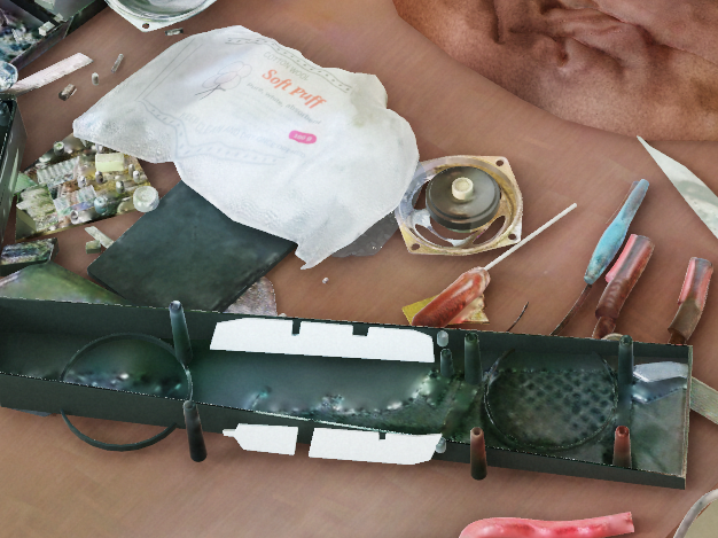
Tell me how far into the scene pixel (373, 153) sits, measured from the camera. 2.30 m
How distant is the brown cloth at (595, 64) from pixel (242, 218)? 0.26 m
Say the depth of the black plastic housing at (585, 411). 2.21 m
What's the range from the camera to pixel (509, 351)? 2.23 m
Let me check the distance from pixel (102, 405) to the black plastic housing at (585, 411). 0.30 m
